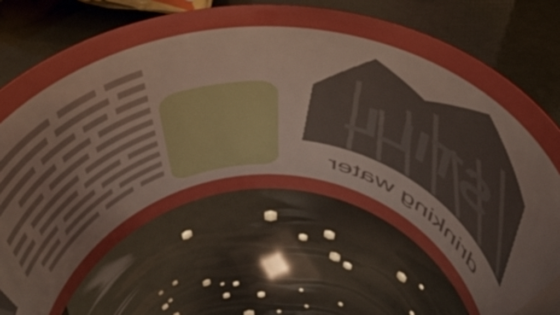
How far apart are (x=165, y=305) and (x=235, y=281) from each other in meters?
0.02

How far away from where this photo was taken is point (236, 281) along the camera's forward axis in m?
0.12

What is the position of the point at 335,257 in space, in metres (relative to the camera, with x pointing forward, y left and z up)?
(0.108, -0.011, -0.020)

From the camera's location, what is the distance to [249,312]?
0.13 meters

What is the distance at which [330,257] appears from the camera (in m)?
0.11

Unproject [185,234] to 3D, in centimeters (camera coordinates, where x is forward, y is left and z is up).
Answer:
(10.2, 1.8, -1.4)

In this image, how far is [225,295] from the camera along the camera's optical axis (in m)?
0.12

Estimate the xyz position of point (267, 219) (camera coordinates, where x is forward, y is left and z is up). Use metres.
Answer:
(0.105, 0.002, -0.012)

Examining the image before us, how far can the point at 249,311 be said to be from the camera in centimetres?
12.8

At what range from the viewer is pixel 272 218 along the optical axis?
0.10m

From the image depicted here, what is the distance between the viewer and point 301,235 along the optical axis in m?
0.11

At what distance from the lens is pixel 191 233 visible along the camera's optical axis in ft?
0.34

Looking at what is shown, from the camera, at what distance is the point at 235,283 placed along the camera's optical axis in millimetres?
119
